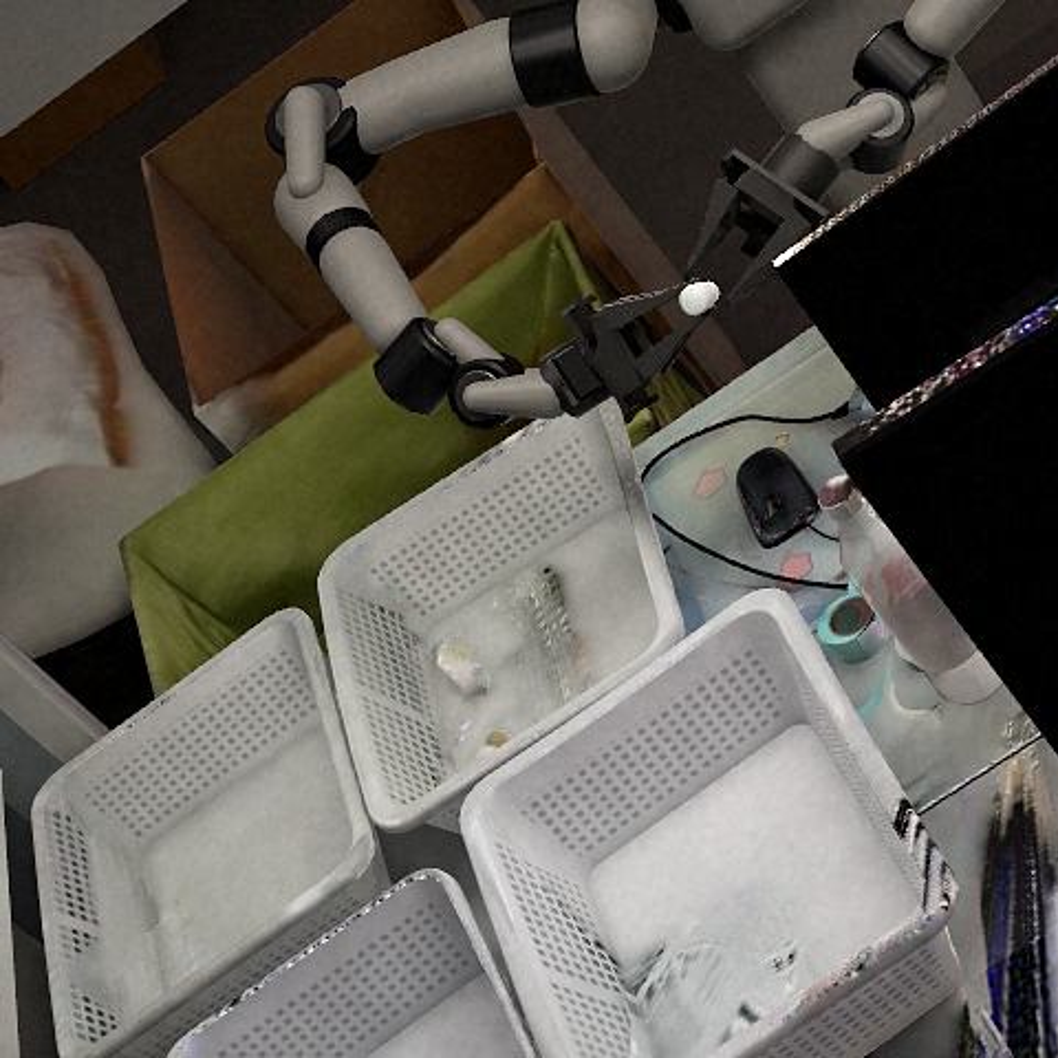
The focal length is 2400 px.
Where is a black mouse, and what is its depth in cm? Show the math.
Location: (763, 497)
Endpoints: (745, 512), (805, 476)
Size in the image = √((805 - 745)² + (512 - 476)²) = 70 px
Actual size ≈ 6.1 cm
Depth = focal length · actual size / size in the image = 2400 · 6.1 / 70 = 209.1 cm
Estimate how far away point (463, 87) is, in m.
2.08
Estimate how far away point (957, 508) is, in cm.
145.7
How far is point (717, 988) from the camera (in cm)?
177.1
